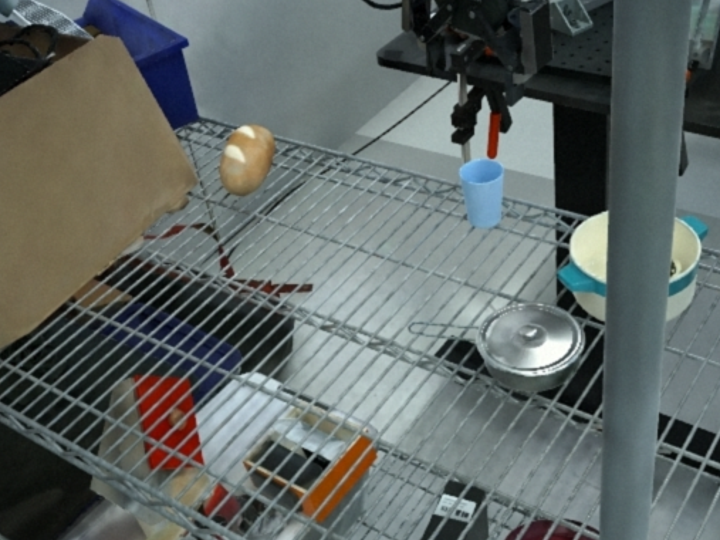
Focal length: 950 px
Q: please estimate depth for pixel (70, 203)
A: approx. 109.7 centimetres
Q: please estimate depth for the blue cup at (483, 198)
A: approx. 105.2 centimetres
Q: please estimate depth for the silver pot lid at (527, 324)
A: approx. 89.3 centimetres
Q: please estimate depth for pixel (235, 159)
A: approx. 117.9 centimetres
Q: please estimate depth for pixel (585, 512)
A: approx. 162.8 centimetres
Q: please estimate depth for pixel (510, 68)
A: approx. 84.7 centimetres
